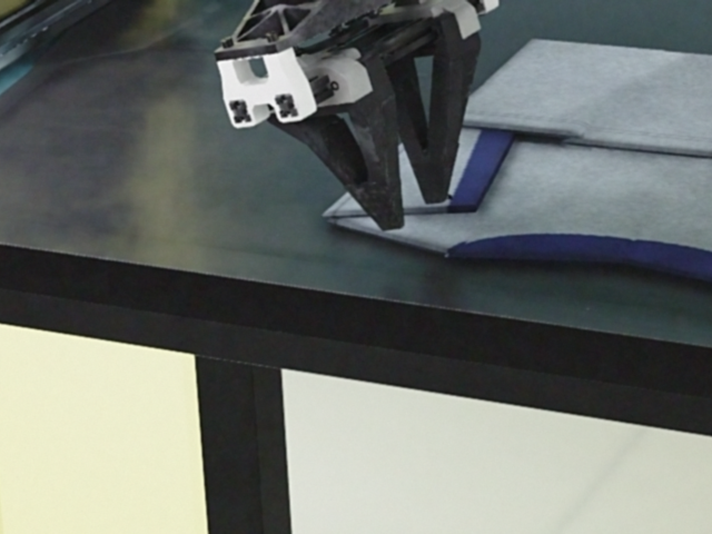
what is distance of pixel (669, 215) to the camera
1.45 m
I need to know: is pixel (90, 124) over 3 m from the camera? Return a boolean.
false
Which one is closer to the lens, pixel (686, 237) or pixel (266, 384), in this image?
pixel (686, 237)
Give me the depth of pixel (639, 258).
1.40 m
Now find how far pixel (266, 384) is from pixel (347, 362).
0.79 m
